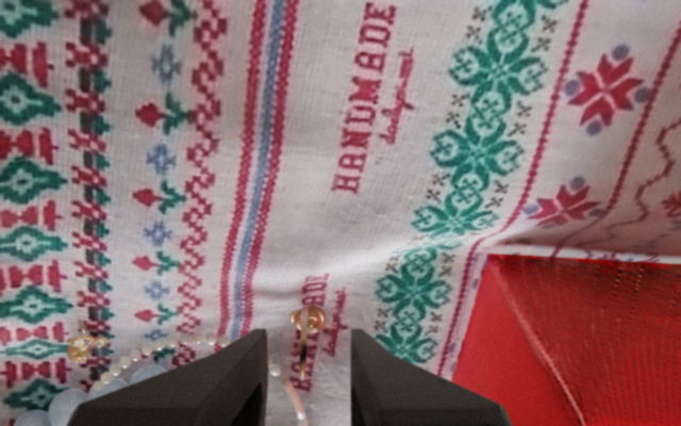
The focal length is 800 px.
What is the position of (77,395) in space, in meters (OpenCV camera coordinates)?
(-0.068, 0.047, 0.206)

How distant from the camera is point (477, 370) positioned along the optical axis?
207 millimetres

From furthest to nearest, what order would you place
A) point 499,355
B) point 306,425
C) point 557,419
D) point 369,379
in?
1. point 306,425
2. point 499,355
3. point 557,419
4. point 369,379

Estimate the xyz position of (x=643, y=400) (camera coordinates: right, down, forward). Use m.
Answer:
(0.063, 0.039, 0.167)

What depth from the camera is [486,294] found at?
0.662 feet

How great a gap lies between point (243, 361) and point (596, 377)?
2.96 inches

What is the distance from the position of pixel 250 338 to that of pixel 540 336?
0.211 feet

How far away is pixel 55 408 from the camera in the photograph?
204 mm

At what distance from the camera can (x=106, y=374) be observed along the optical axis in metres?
0.20

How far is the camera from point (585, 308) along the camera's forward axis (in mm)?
190

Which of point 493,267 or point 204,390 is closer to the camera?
point 204,390

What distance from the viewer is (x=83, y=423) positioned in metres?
0.11

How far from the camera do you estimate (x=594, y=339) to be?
7.12 inches

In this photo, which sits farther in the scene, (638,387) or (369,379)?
(638,387)

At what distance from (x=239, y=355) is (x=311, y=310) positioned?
5.3 cm

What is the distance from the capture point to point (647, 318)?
0.625 feet

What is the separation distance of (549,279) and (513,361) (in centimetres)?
2.5
